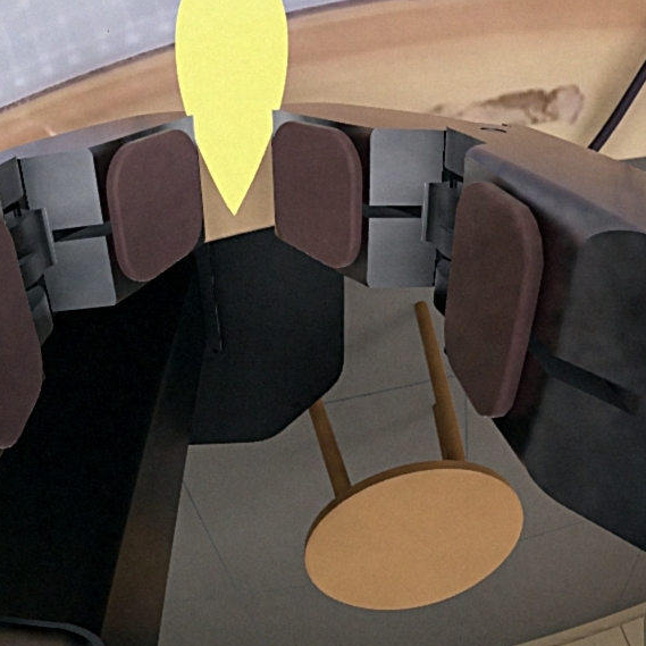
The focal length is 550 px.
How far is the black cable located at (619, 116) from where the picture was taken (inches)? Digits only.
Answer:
6.4
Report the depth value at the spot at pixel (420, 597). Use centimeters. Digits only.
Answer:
78.2
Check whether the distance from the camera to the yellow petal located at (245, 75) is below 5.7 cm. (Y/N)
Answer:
N
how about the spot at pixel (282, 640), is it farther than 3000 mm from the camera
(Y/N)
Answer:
N
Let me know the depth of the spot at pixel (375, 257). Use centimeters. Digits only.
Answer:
11.0
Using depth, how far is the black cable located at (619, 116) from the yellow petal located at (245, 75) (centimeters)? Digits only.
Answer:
12.9
